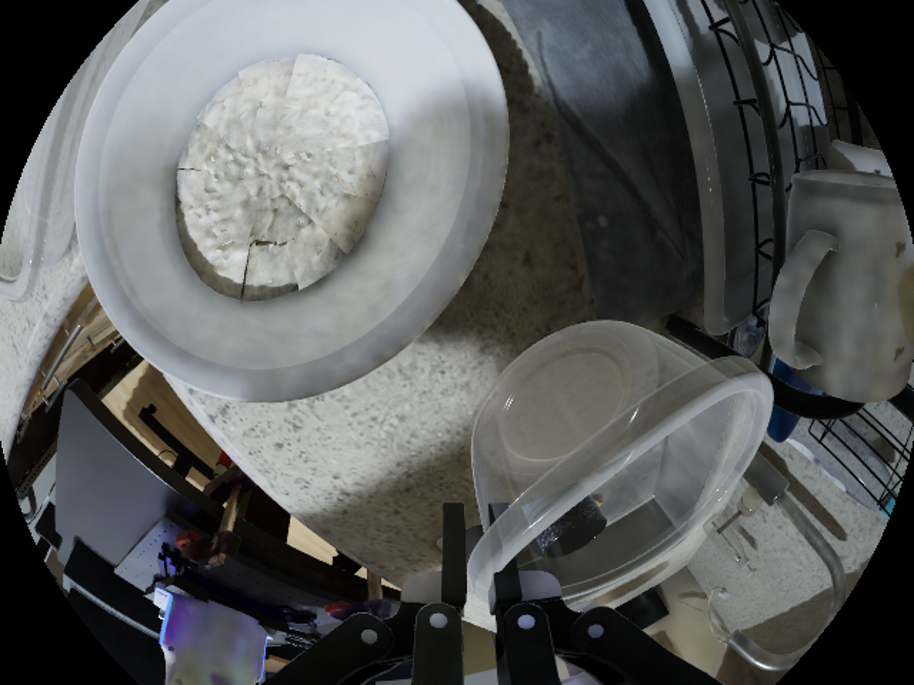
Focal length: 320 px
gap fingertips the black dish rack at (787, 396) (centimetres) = 17
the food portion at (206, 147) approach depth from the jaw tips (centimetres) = 5
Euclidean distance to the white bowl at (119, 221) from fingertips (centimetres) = 17
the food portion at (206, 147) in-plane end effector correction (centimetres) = left by 11; up by 14
